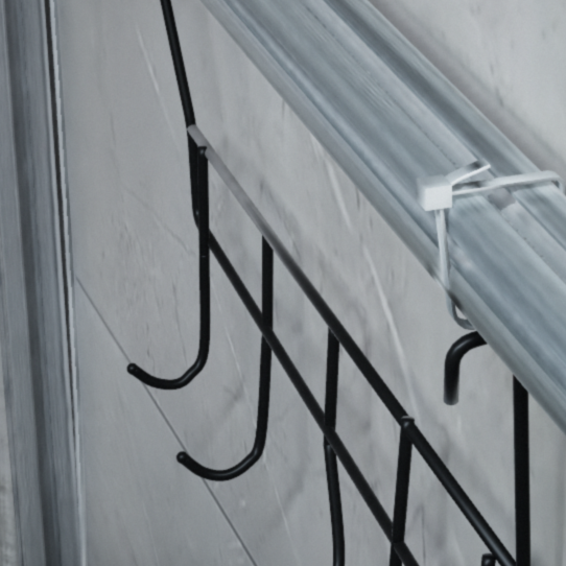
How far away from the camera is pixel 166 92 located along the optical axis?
3.675 feet

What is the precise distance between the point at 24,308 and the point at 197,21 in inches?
13.69

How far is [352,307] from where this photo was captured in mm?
909

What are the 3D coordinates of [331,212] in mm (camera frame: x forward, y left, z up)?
(916, -17, 24)

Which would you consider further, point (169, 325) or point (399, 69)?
point (169, 325)

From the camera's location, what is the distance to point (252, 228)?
1024 millimetres

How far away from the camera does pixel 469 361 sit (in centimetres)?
79.3

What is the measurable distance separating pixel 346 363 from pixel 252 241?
0.373 ft

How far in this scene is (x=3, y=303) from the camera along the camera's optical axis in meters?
1.369

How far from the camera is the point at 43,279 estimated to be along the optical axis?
4.468ft

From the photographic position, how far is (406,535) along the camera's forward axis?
34.91 inches

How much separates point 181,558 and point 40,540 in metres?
0.208

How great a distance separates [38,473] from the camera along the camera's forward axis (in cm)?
140.8

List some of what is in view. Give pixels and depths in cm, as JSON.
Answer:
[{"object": "black wire hook rack", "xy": [269, 342], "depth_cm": 94.7}]

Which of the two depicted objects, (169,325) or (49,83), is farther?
(49,83)

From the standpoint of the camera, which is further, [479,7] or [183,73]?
[183,73]

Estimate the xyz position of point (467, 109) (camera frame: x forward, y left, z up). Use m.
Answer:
(0.723, -0.050, 0.047)

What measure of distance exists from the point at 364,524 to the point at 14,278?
46.0 cm
